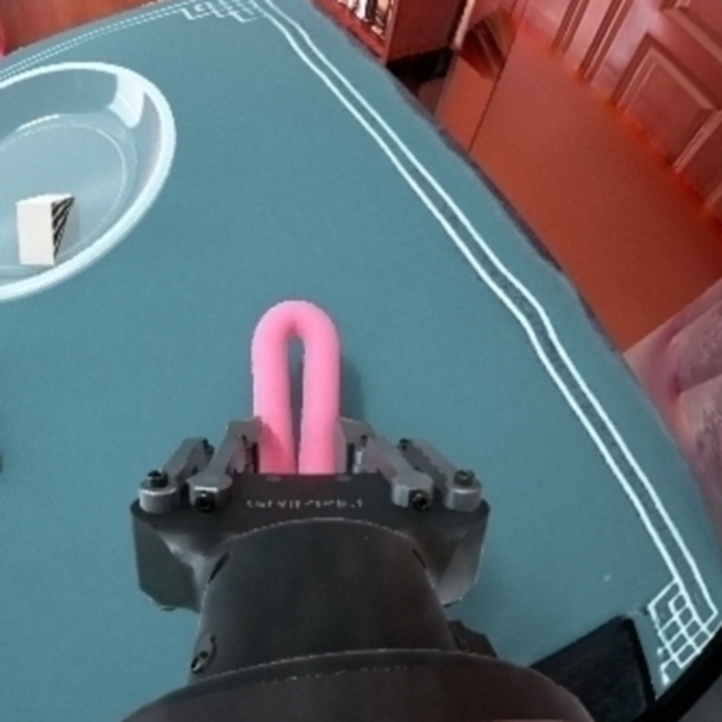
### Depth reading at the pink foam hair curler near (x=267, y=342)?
Along the camera's viewing axis, the pink foam hair curler near (x=267, y=342) is 235 mm out.

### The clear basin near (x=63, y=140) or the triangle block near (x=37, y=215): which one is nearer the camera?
Out of the clear basin near (x=63, y=140) and the triangle block near (x=37, y=215), closest to the camera is the triangle block.

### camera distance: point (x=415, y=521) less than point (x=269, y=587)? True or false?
False

